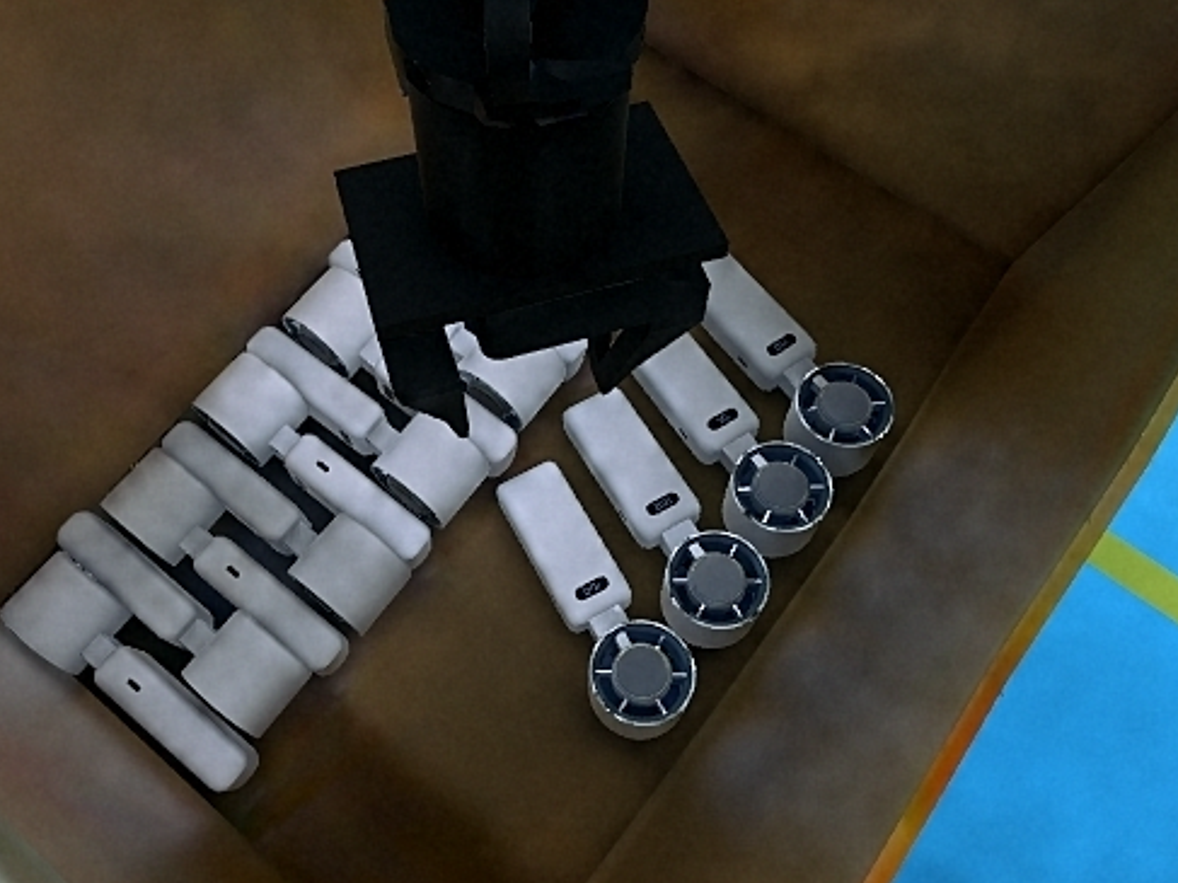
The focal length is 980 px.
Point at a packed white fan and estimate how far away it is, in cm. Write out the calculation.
Pixel: (458, 465)
Edges: (263, 328), (467, 498)
Span in the image = √((467 - 263)² + (498 - 328)²) = 266 px
Physical span ≈ 16.8 cm
Depth = focal length · physical span / span in the image = 980 · 16.8 / 266 = 61.9 cm
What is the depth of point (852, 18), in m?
0.584
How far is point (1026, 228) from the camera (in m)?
0.629
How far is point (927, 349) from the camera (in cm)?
64.4
